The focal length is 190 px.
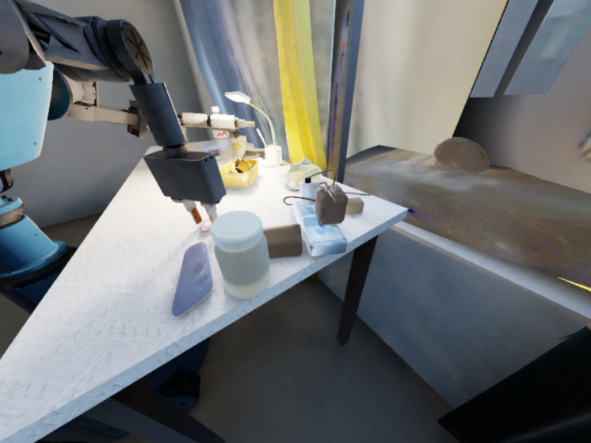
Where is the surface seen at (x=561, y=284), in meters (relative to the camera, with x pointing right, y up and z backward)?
(0.611, -0.147, -0.439)

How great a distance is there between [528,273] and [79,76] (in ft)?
3.129

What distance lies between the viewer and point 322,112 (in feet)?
2.441

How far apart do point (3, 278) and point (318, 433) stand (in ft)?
3.347

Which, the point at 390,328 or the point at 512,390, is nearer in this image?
the point at 512,390

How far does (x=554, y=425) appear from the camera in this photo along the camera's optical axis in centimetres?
36.6

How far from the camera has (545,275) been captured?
0.462 meters

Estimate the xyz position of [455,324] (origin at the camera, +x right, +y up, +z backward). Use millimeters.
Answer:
(504, -327, -594)

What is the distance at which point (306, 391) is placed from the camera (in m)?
0.755

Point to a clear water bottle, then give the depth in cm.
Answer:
[221,143], 86.9 cm

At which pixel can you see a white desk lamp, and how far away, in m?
[276,153], 0.811 m

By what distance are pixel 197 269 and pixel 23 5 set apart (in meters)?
0.317

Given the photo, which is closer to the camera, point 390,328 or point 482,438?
point 482,438

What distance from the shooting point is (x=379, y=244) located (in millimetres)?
732

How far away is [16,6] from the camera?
15.8 cm

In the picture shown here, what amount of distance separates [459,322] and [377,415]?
47.6cm

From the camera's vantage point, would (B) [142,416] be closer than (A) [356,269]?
Yes

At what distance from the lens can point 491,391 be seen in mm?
473

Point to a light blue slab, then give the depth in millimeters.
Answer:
(306, 215), 415 millimeters

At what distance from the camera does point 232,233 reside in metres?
0.225

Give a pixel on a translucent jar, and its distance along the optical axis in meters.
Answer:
[237, 273], 0.240 meters
